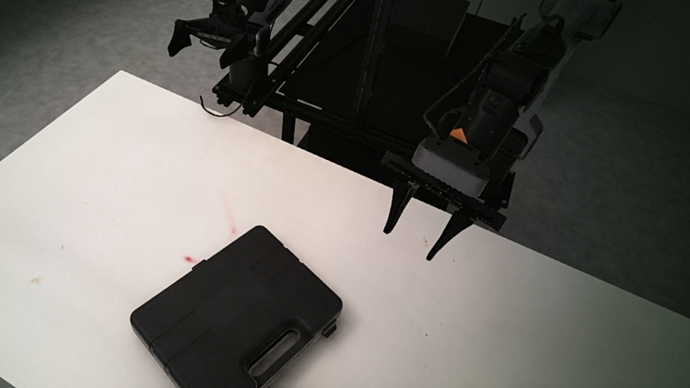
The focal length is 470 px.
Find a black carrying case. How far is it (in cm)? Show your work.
Location: (199, 345)
Edges: (166, 374), (307, 267)
Size in pixels = √((307 - 166)² + (374 - 267)²) = 177 px
True size ≈ 26.9 cm
Depth = focal length · true size / size in pixels = 470 · 26.9 / 177 = 71.4 cm
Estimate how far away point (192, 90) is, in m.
2.30
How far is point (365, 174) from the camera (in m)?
1.46
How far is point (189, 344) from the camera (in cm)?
69.7
